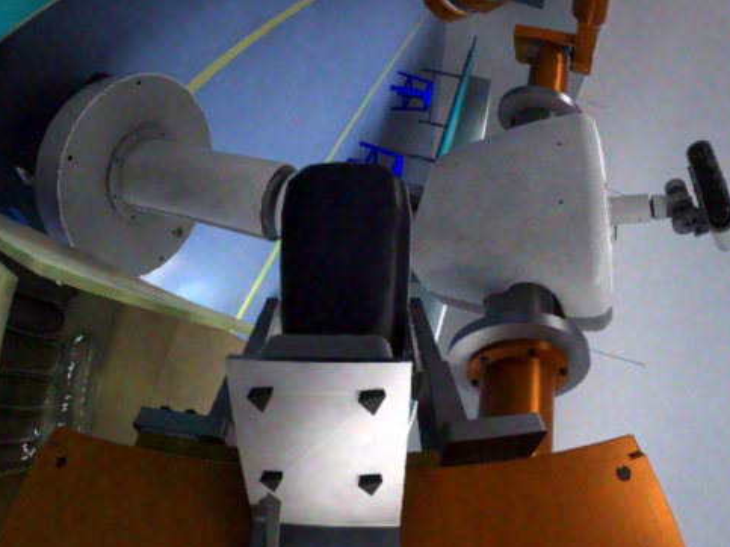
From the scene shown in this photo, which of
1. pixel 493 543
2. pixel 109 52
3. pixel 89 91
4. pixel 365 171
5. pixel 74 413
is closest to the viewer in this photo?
pixel 493 543

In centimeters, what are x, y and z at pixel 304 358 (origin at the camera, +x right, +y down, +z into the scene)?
(-0.9, 1.2, 5.0)

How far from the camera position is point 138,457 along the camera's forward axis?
0.207 feet

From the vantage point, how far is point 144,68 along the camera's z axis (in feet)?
3.02

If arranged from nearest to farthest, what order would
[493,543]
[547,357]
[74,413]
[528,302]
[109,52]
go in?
[493,543] < [547,357] < [528,302] < [74,413] < [109,52]

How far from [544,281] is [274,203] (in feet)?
1.53

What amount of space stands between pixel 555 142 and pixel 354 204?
1.374 feet

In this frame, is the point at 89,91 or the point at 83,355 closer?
the point at 83,355

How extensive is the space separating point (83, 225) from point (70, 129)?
0.728ft

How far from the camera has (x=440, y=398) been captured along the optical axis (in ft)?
0.31

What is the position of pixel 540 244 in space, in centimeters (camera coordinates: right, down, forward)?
(19.2, -3.2, 35.9)

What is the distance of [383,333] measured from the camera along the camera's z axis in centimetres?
12.9

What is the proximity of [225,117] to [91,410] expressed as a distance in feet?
4.55

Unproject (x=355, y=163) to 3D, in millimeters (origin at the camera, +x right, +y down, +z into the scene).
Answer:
(-3, -41, 129)

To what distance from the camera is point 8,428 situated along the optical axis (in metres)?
0.28

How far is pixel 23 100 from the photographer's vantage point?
21.69 inches

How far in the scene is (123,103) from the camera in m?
0.62

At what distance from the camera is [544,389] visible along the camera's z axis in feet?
1.00

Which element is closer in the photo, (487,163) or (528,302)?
(528,302)

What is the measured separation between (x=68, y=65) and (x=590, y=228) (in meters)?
1.25

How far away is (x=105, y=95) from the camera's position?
0.56 metres

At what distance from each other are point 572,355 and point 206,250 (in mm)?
1651

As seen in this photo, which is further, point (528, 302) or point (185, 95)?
point (185, 95)
